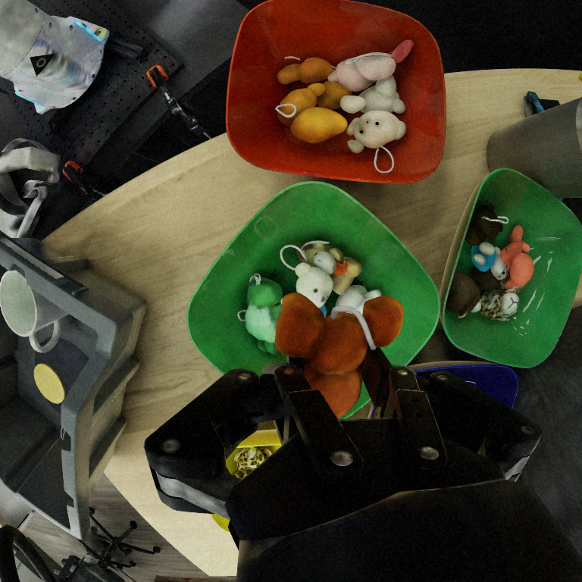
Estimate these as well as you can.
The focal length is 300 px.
(1) Tell me the distance from the viewpoint to the toys seen at <386, 123>. (in centimetres) Digits only.
Solution: 25.5
(2) If I'm looking through this camera, how far away is the orange-brown plush animal seen at <312, 336>, in centimetres? Digits only.
Solution: 13.7
(3) Which is farther from the spot the photo was taken from, the spot at <561, 188> or the dark plush bear seen at <477, 227>?
Solution: dark plush bear seen at <477, 227>
(4) The spot at <116, 355> or the spot at <45, 232>, farther from camera?
Solution: spot at <45, 232>
(5) Which one is less deep in the scene, the spot at <382, 252> or the spot at <52, 436>?
Solution: spot at <382, 252>
(6) Which is closer to where the photo was taken from, the spot at <471, 51> or the spot at <564, 167>?
Solution: spot at <564, 167>
(7) What's the straight distance from the orange-brown plush animal seen at <312, 336> over to the dark plush bear seen at <477, 227>, in centimetres? Digits only.
Solution: 26.6
